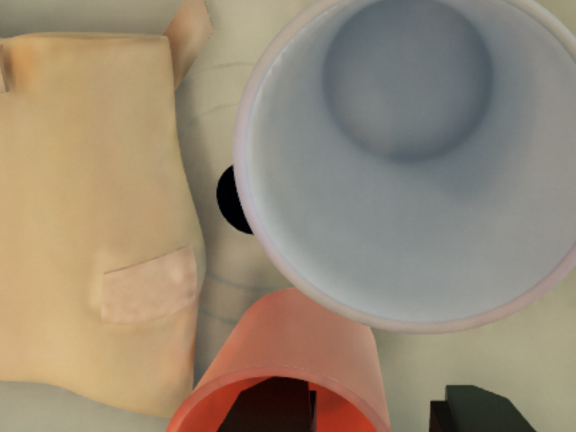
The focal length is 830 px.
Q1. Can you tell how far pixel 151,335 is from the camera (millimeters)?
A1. It's about 180mm away.

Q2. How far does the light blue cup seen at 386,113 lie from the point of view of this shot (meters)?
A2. Close to 0.172m.

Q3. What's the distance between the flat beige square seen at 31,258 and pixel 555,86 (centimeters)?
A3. Straight line: 11.3cm.

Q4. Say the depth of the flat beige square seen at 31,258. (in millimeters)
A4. Roughly 178mm from the viewpoint.

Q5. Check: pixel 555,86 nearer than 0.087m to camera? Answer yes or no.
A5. no

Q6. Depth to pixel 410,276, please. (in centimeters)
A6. The camera is 12.8cm from pixel 410,276.

